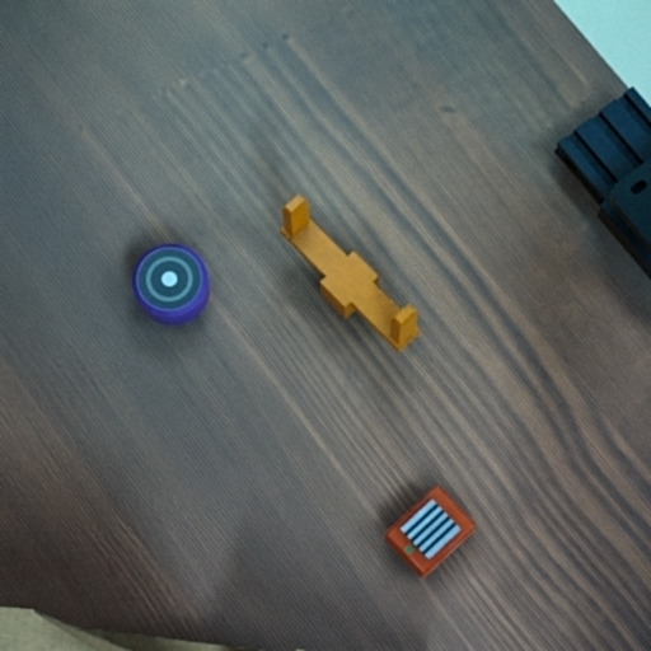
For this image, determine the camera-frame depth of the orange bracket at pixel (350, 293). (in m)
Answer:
1.177 metres.
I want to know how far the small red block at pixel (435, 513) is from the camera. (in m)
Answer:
1.151 metres.
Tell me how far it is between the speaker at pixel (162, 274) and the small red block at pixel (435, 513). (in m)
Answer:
0.219 metres.
